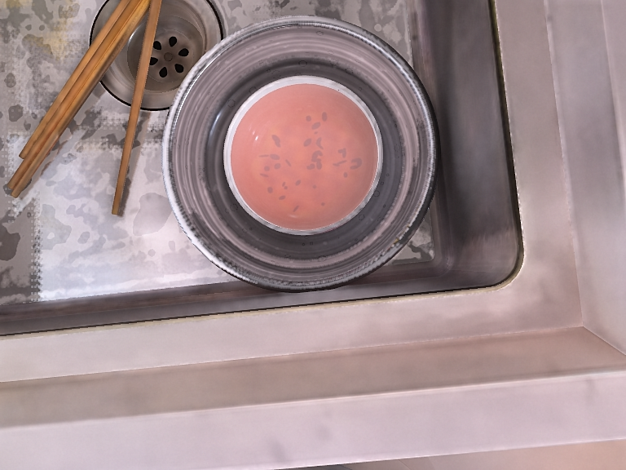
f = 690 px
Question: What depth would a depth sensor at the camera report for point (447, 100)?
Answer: 19.2 inches

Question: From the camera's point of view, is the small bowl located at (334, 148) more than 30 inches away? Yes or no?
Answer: No

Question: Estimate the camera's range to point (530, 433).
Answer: 12.2 inches

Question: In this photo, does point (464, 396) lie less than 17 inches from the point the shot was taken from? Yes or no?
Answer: Yes

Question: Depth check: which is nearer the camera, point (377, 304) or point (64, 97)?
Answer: Point (377, 304)

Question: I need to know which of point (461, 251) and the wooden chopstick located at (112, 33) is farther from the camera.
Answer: The wooden chopstick located at (112, 33)

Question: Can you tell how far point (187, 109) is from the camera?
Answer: 20.7 inches

